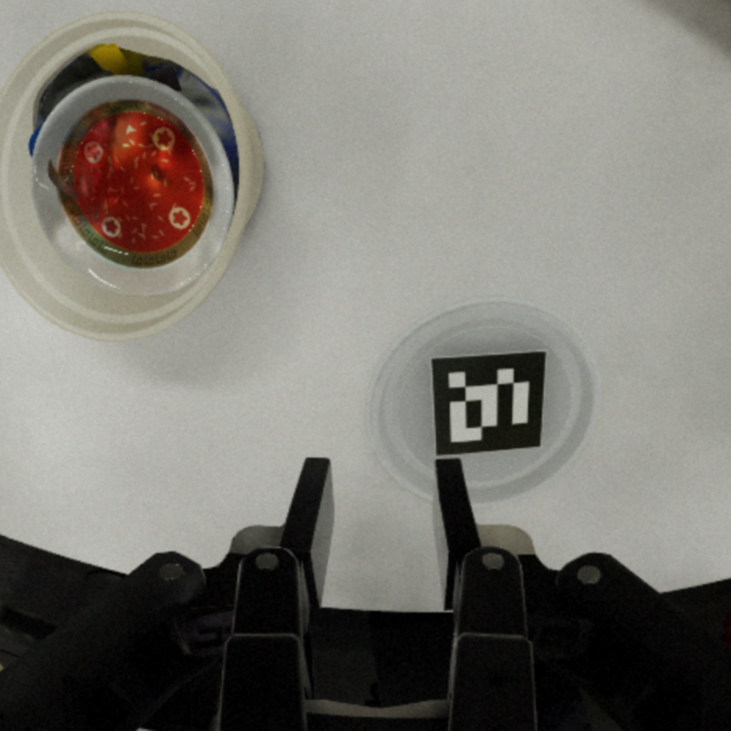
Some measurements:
tool-frame up/down offset to the spot at pixel (64, 506): down by 123 mm
tool-frame up/down offset to the translucent tub at pixel (71, 308): up by 39 mm
tool-frame up/down offset to the spot at pixel (464, 32): up by 148 mm
the round tub lid at pixel (502, 425) offset from gripper (L/R): right by 58 mm
forward gap from the jaw tips along the approach axis to the translucent tub at pixel (71, 308): 44 mm
lateral gap from the fingertips to the translucent tub at pixel (71, 308): left by 121 mm
side shift to align with the spot at pixel (64, 506): left by 223 mm
the spot at pixel (464, 32) L-R distance from jaws: right by 34 mm
